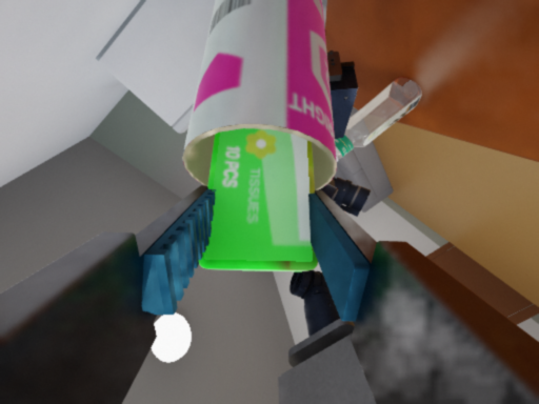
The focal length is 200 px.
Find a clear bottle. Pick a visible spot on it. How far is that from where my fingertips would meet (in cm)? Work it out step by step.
Where the fingertips would meet: pixel (261, 207), depth ≈ 8.7 cm
Clear bottle: pixel (396, 102), depth ≈ 38.0 cm
Ahead = object depth - fingertip depth = 38.0 - 8.7 = 29.3 cm
Right of the fingertips ≈ 24.6 cm
Down from the fingertips ≈ -19.2 cm
Distance = √(ahead² + right² + down²) = √(29.3² + 24.6² + (-19.2)²) = 42.8 cm
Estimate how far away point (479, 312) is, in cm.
2.3
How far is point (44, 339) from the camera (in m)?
0.021
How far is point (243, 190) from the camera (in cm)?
8.1
